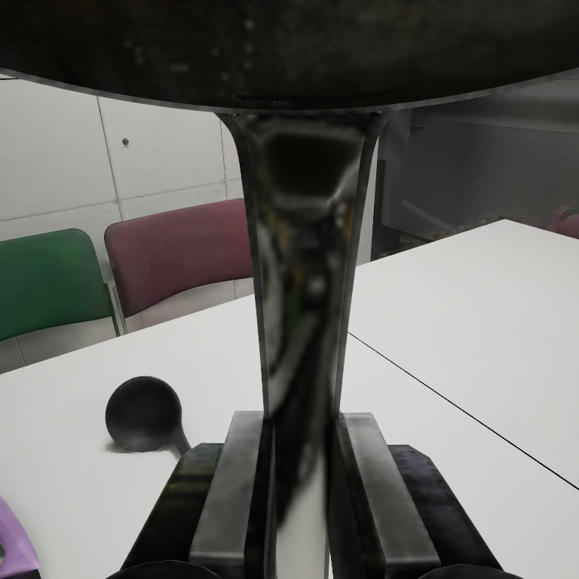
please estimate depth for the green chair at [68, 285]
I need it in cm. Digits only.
120.1
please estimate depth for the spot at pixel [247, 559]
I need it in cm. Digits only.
3.7
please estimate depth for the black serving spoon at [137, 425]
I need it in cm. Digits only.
55.9
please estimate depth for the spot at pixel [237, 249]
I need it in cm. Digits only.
141.8
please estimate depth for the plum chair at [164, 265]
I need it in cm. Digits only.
130.7
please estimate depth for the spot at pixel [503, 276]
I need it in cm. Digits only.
94.2
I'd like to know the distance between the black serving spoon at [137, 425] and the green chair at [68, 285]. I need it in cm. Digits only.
78.1
